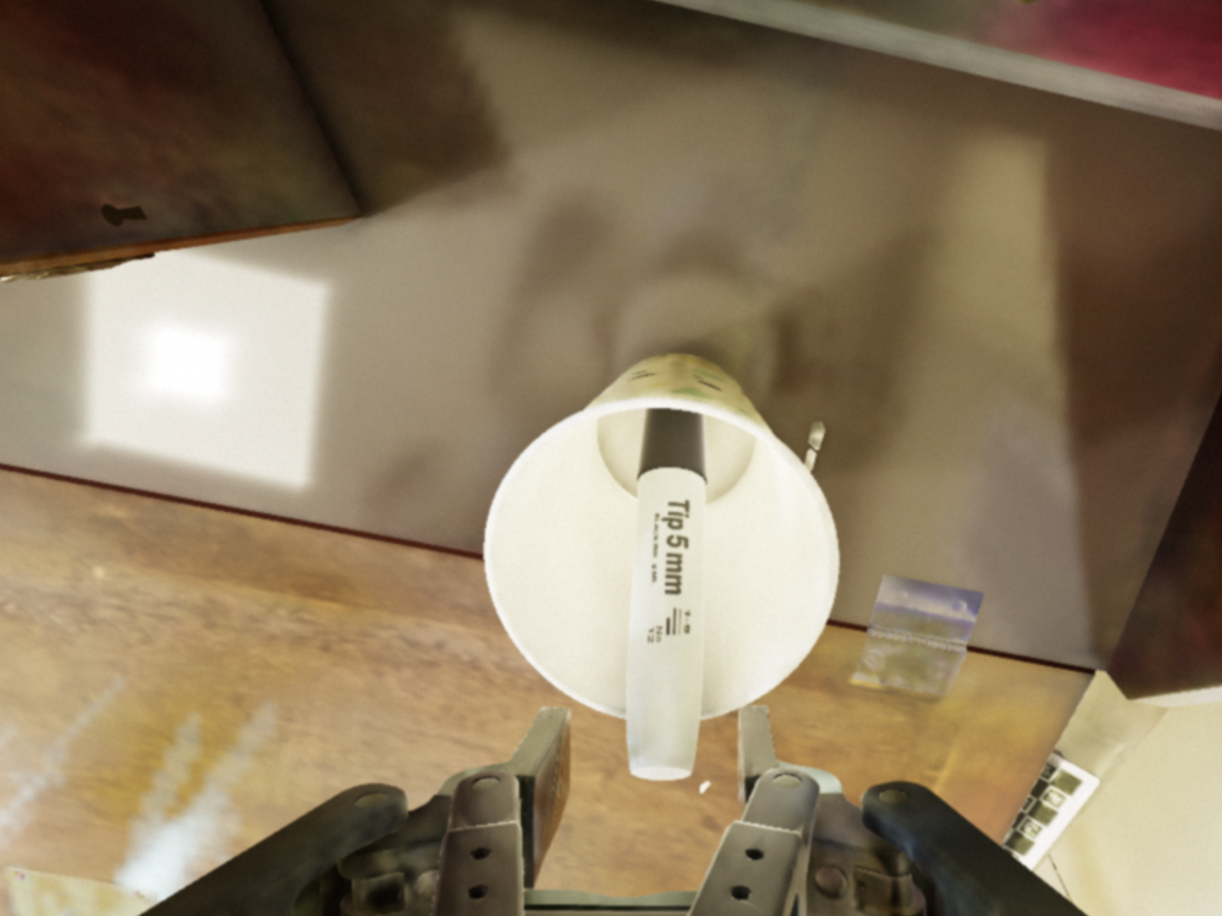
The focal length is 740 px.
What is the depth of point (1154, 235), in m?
0.27
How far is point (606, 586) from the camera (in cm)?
23.4
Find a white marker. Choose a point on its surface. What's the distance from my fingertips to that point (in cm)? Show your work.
Where the fingertips would meet: at (656, 742), depth ≈ 18.2 cm
White marker: at (675, 554), depth ≈ 21.1 cm
Ahead = object depth - fingertip depth = 21.1 - 18.2 = 2.9 cm
Right of the fingertips ≈ 0.3 cm
Down from the fingertips ≈ -4.0 cm
Distance = √(ahead² + right² + down²) = √(2.9² + 0.3² + (-4.0)²) = 4.9 cm
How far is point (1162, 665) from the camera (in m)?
0.29
